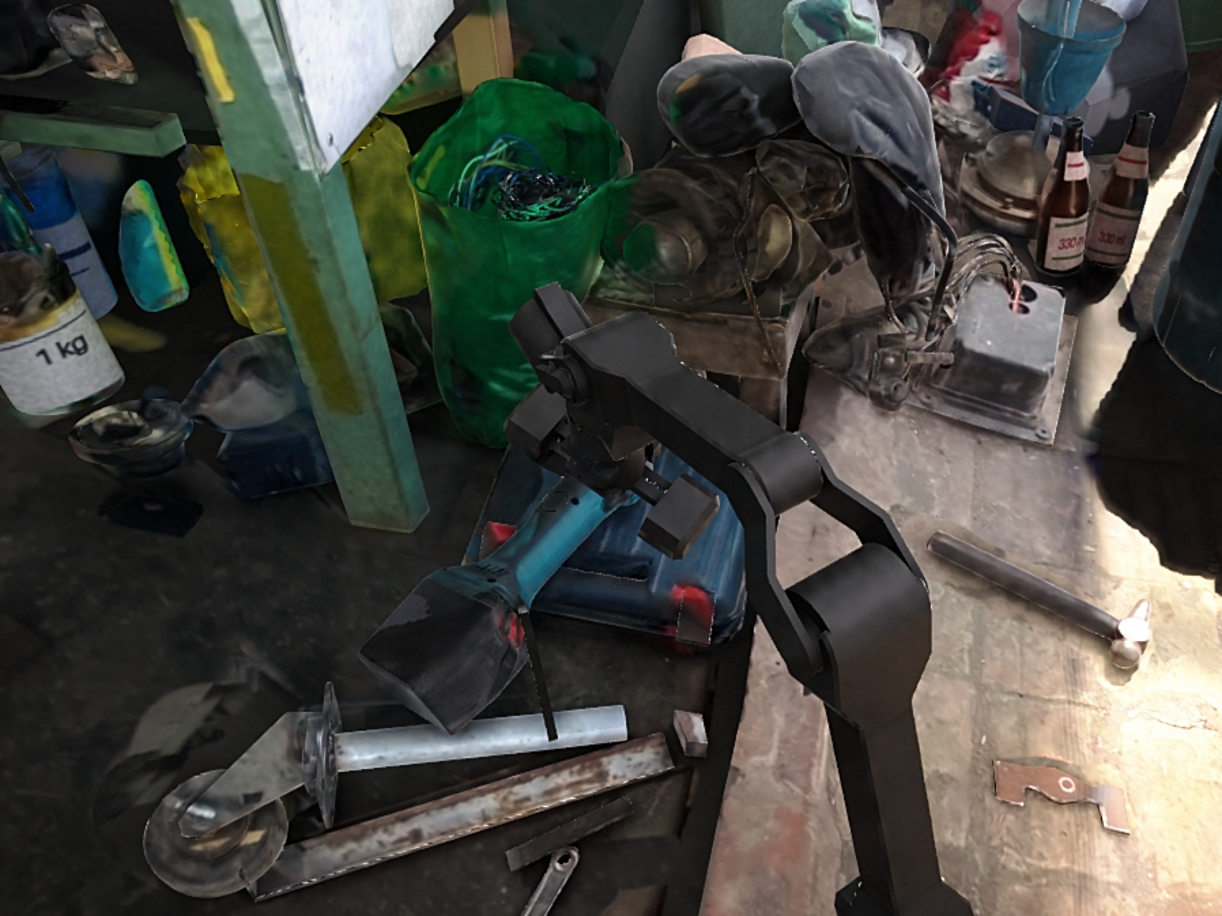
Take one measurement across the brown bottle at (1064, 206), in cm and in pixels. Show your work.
Physical size ≈ 20.9 cm
Edge pixels: (1056, 274), (1075, 117)
Size in pixels = √((1075 − 1056)² + (274 − 117)²) = 158 px
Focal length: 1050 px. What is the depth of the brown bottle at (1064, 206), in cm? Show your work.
Distance from the camera = focal length × physical size / size in pixels = 1050 × 20.9 / 158 = 138.9 cm
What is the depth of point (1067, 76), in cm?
137.7
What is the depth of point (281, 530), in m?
1.191
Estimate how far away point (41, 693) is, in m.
1.037
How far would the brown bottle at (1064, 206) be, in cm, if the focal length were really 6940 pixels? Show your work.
Distance from the camera = focal length × physical size / size in pixels = 6940 × 20.9 / 158 = 918.0 cm
